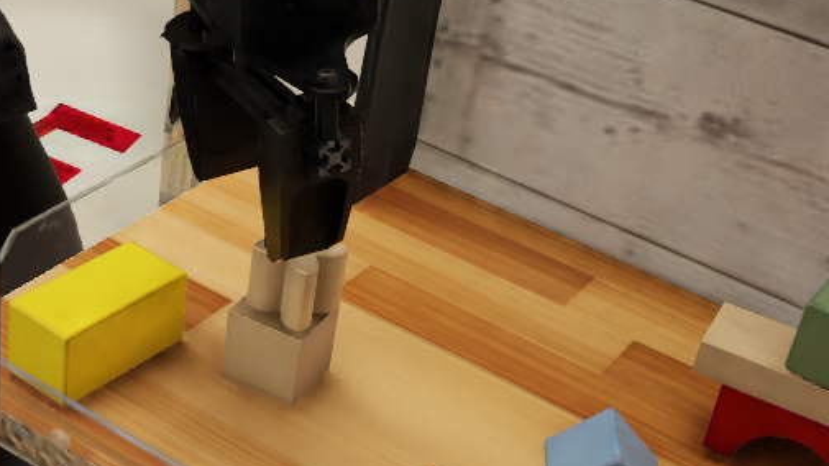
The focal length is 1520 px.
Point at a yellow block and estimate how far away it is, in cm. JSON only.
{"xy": [104, 312], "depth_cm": 51.6}
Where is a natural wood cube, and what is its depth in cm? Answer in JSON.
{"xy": [283, 379], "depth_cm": 52.9}
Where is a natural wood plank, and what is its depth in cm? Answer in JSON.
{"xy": [751, 351], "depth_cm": 51.5}
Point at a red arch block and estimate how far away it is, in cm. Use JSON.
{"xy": [731, 412], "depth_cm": 52.7}
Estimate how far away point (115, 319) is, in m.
0.52
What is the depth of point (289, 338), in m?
0.52
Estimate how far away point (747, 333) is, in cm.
52.4
